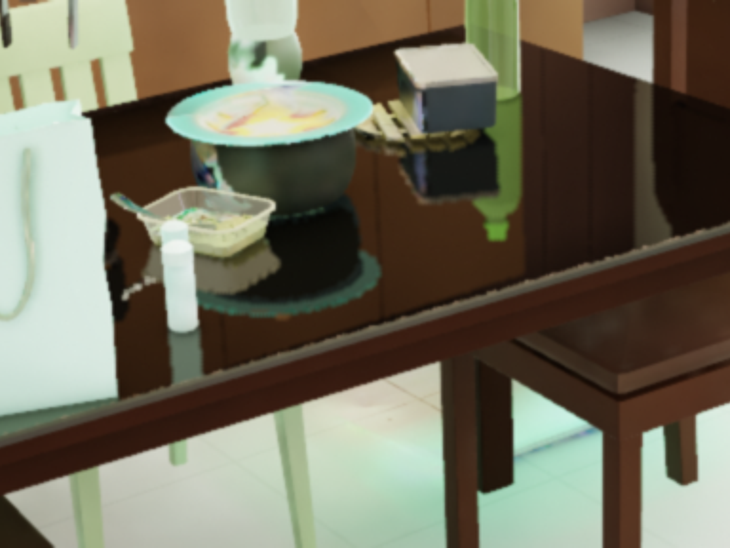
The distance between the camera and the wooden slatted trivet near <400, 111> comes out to 2.80 m.
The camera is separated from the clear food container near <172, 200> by 2.45 m.
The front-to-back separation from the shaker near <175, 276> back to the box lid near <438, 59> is 0.64 m.
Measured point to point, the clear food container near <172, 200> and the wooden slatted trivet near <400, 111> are 0.47 m apart.
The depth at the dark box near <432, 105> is 2.68 m.
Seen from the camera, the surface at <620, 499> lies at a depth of 2.74 m.
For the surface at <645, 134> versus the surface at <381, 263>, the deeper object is the surface at <645, 134>.
